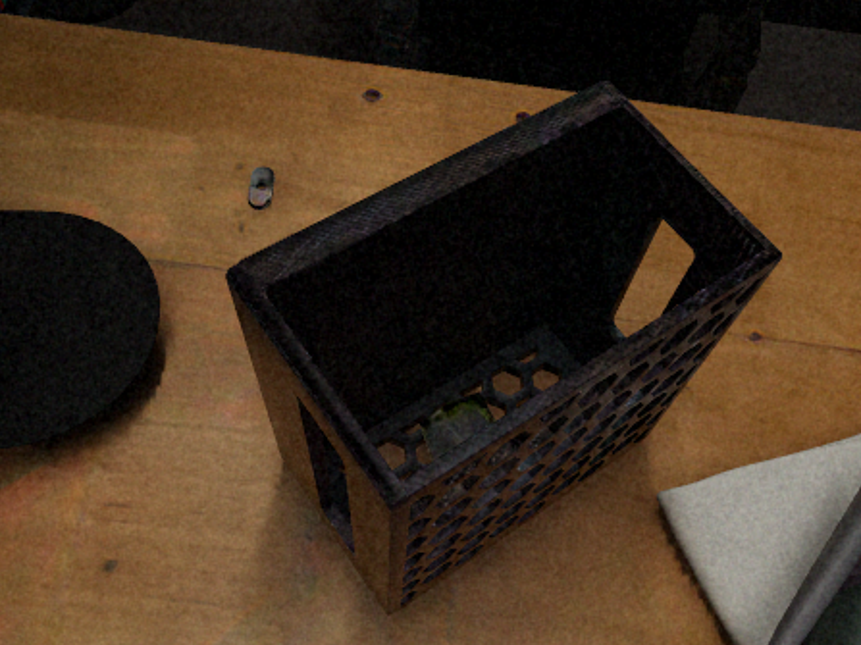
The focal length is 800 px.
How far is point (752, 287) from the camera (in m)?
0.236
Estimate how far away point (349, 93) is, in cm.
41.7
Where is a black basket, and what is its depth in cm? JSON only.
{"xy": [386, 287], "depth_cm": 24.4}
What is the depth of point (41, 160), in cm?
38.2
